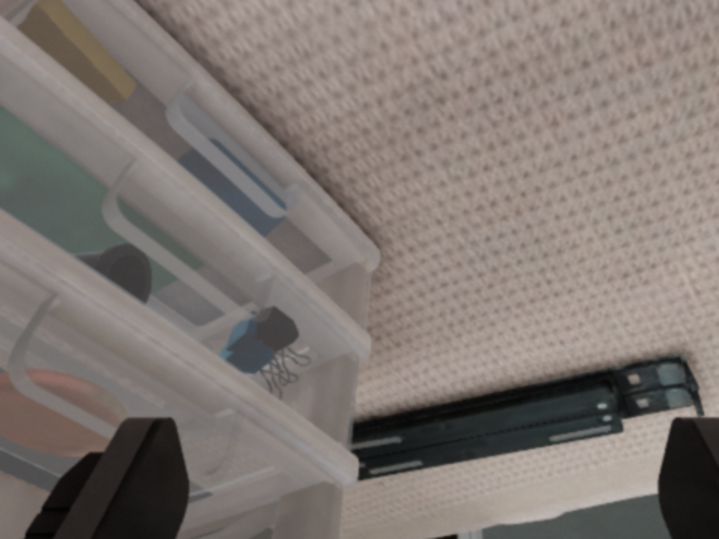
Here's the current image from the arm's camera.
1. Q: distance between the black folded stand @ (536, 412) and the spot at pixel (611, 350)?
2.8 inches
2. How far into the scene is the spot at pixel (689, 475), counting from the camera?
3.8 inches
3. Do you think the black folded stand @ (536, 412) or the spot at pixel (165, 189) is closer to the camera?
the spot at pixel (165, 189)
